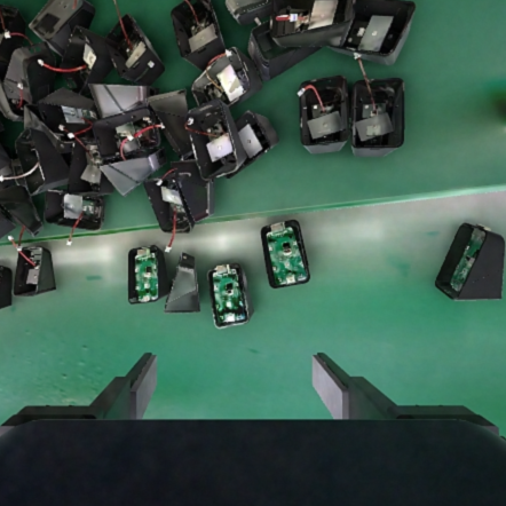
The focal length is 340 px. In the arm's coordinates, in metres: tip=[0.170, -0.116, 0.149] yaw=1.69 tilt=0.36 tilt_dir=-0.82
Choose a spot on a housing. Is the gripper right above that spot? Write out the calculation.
Housing: pixel (191, 21)
Going straight down, the gripper lands at: (274, 281)
Offset right in the image ≈ -0.094 m
Offset up in the image ≈ 0.260 m
Image right, in the arm's axes = (cos(yaw), sin(yaw)) = (cos(1.69), sin(1.69)) = (-0.119, 0.993)
Image up, in the arm's axes = (-sin(yaw), cos(yaw)) = (-0.993, -0.119)
Move = offset right × image right + offset up × image up = -0.094 × (-0.119, 0.993) + 0.260 × (-0.993, -0.119) = (-0.247, -0.124) m
New position = tip + move = (0.170, -0.116) + (-0.247, -0.124) = (-0.077, -0.240) m
Length of the move = √((-0.247)² + (-0.124)²) = 0.276 m
Lined up (within 0.02 m)? 0.276 ≥ 0.02, so no
